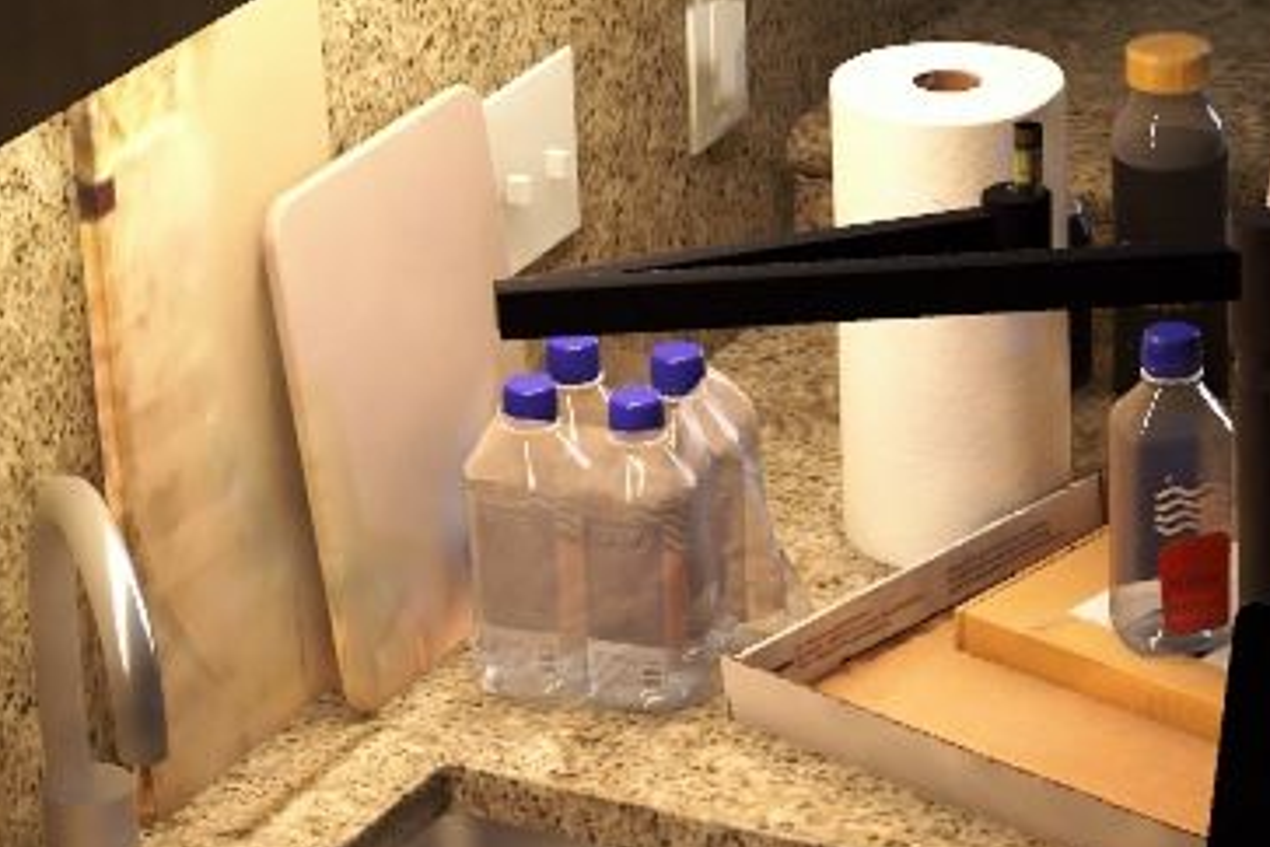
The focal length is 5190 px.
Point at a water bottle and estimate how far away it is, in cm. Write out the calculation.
Position in the image: (1191, 488)
Opposite edges: (1172, 382), (1172, 654)
Size in the image = 654 - 382 = 272 px
Physical size ≈ 15.2 cm
Distance from the camera = focal length · physical size / size in the image = 5190 · 15.2 / 272 = 290.0 cm
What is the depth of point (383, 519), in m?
2.861
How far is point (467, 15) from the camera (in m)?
2.949
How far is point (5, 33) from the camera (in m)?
2.032
